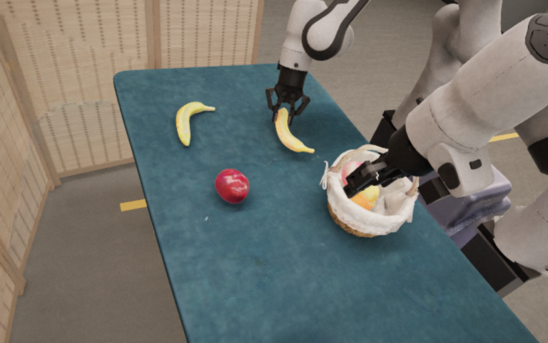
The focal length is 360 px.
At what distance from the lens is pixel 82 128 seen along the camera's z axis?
5.023 ft

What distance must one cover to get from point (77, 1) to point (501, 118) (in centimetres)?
130.6

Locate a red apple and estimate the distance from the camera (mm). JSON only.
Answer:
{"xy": [226, 183], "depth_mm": 837}

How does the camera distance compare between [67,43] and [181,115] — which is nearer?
[181,115]

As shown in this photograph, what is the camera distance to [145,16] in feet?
4.378

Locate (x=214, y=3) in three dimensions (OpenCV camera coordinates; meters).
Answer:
(-0.233, -0.655, 1.411)

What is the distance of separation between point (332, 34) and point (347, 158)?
0.931 feet

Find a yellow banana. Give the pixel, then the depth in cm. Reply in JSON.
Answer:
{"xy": [285, 138], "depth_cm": 101.0}

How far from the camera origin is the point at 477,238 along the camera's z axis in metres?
0.998

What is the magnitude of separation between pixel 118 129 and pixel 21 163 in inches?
16.25

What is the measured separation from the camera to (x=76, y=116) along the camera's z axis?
147.8 cm

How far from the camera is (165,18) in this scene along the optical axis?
1373 mm

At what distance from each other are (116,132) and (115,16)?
0.536 meters

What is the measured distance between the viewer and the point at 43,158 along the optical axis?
5.031ft

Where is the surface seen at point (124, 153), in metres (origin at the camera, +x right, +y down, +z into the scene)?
(-0.723, -0.085, 1.744)

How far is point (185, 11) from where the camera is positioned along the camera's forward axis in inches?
54.52

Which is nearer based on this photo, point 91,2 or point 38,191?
point 91,2

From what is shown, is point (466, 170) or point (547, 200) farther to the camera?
point (547, 200)

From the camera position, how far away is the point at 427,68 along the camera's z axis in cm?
110.8
